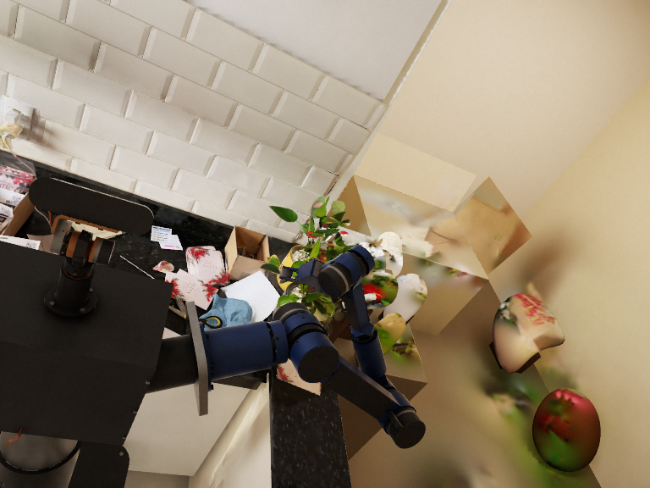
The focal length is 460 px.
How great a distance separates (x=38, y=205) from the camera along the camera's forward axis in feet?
1.96

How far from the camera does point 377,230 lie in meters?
2.95

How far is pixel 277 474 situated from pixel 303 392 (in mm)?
254

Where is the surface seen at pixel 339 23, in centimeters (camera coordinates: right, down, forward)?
(4.4, -65.7, 136.0)

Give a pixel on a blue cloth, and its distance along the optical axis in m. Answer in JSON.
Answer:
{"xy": [238, 313], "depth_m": 1.477}

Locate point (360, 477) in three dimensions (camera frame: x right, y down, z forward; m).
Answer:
(0.178, 1.179, 2.310)

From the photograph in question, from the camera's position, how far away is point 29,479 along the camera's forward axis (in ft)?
2.90

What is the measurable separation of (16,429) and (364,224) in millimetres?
2420

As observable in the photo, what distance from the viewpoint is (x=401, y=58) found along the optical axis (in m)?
1.45

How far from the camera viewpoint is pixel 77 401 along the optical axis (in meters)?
0.71

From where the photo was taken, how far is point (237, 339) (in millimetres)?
841

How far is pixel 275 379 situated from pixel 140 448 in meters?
0.73

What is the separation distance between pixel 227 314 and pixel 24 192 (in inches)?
27.99

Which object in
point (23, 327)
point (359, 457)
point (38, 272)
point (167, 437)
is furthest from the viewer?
point (359, 457)

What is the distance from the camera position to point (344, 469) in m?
1.20

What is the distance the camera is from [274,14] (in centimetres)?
132.6

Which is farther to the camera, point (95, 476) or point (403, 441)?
point (95, 476)

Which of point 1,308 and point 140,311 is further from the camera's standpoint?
point 140,311
